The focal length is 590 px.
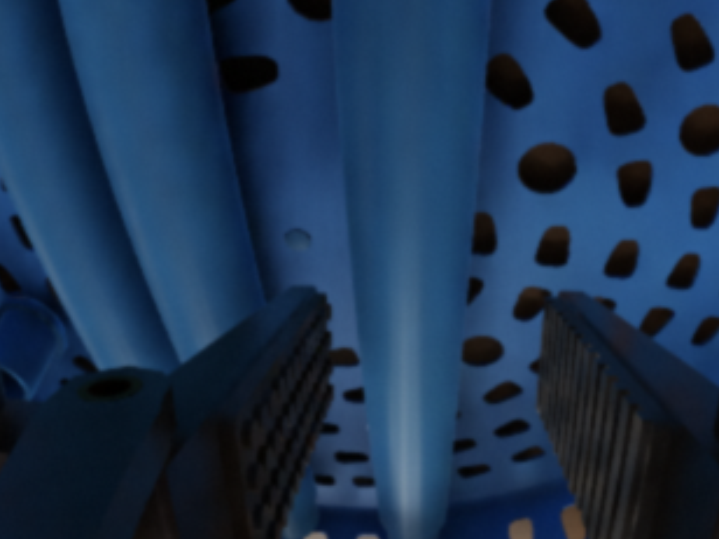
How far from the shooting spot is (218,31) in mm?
91

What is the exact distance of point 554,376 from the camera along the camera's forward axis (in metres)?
0.090

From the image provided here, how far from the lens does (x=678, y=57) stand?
87 mm

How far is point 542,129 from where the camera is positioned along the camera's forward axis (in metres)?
0.097

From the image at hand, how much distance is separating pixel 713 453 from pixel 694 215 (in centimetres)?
8.3

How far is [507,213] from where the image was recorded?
4.31 inches

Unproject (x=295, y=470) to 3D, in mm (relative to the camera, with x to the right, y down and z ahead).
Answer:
(-9, 28, 78)

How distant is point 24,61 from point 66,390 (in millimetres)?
58

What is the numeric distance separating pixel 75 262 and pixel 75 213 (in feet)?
0.033

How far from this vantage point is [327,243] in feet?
0.390

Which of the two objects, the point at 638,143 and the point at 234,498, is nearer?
the point at 234,498

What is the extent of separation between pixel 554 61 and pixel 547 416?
0.197 feet

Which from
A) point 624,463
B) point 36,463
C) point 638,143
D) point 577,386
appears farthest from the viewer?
point 638,143

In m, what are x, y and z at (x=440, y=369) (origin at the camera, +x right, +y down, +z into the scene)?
(0.015, 0.019, 0.111)

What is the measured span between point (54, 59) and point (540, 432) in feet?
0.484

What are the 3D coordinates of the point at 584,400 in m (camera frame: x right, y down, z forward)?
(0.029, 0.017, 0.072)

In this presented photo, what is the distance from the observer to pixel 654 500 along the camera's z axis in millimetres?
51

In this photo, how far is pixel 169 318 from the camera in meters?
0.108

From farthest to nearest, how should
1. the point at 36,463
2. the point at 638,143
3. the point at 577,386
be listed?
the point at 638,143 > the point at 577,386 > the point at 36,463

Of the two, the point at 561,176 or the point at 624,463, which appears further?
the point at 561,176

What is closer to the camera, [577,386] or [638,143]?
[577,386]

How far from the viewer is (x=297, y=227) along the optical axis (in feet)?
0.384

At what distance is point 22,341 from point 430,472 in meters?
0.106
